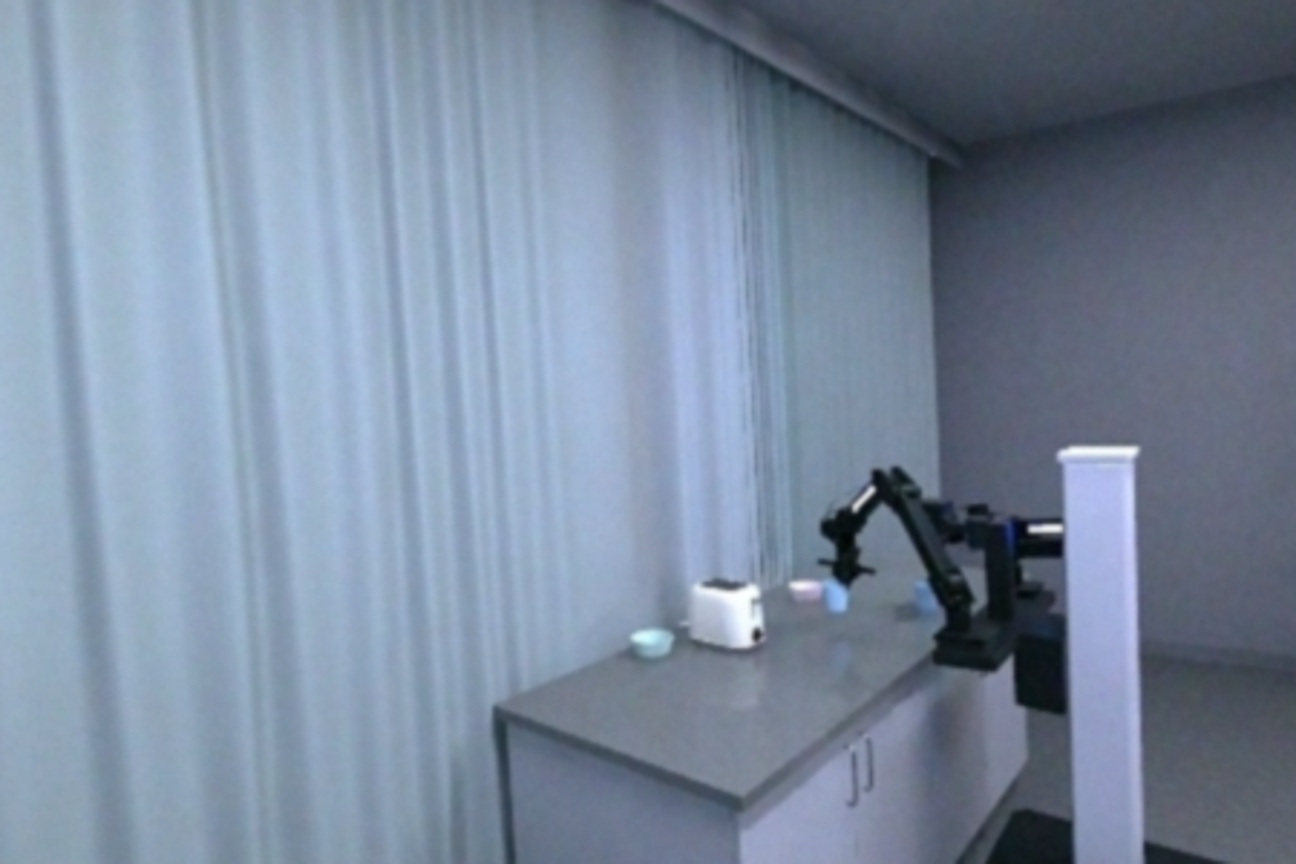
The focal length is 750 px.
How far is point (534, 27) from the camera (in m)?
1.999
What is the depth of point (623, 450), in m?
2.239
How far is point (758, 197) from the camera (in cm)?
282.1
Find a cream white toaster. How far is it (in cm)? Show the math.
Location: (718, 606)
Opposite edges: (689, 616), (763, 616)
Apparent span = 763 - 689 = 74 px
Physical span ≈ 21.5 cm
Depth = focal length × physical span / apparent span = 750 × 21.5 / 74 = 217.9 cm
